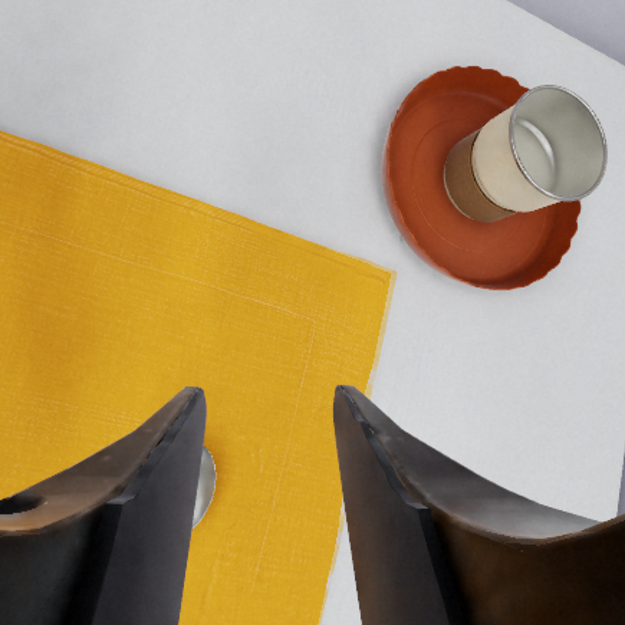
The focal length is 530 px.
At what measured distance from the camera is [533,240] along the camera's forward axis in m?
0.447

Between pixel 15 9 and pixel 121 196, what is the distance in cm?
13.5

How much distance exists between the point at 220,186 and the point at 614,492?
0.394 metres

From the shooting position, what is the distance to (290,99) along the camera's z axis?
37.9 centimetres

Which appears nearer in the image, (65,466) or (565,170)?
(65,466)

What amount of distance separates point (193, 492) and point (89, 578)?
6.6cm

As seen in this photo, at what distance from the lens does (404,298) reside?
40.0 centimetres

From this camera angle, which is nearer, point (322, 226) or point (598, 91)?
point (322, 226)

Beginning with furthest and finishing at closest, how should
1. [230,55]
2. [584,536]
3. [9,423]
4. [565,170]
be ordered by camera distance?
[565,170]
[230,55]
[9,423]
[584,536]

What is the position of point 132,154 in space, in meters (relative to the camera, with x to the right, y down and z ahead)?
(-0.117, -0.103, 0.334)

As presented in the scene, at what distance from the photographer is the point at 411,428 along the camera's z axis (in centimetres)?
39.2

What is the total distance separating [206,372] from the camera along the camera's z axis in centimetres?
33.8

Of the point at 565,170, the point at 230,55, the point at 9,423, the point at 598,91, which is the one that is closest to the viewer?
the point at 9,423

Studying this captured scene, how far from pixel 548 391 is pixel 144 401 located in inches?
12.27

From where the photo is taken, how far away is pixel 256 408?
0.349 metres

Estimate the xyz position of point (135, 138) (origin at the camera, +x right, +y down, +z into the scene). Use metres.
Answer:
(-0.116, -0.114, 0.335)

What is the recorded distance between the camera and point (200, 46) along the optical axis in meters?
0.357

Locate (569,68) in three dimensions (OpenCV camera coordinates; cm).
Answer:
(22.8, -22.0, 48.5)

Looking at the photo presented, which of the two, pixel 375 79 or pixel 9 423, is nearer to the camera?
pixel 9 423

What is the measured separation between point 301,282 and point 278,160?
0.089m

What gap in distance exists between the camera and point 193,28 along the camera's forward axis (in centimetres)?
35.6

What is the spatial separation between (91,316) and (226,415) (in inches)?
4.10

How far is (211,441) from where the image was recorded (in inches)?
13.24
